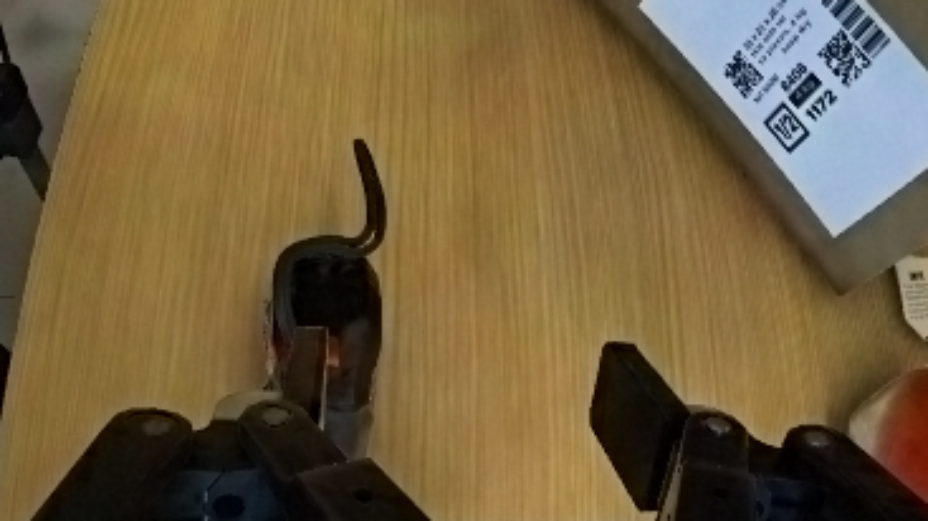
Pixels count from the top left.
Q1. Would you say the point at (795, 130) is less than 15 cm from the gripper's fingertips?
A1. no

Q2. From the wrist camera view, how far is the point at (441, 459) from the fingertips? Answer in a sentence.
A2. The straight-line distance between the gripper tips and the point at (441, 459) is 12.5 cm.

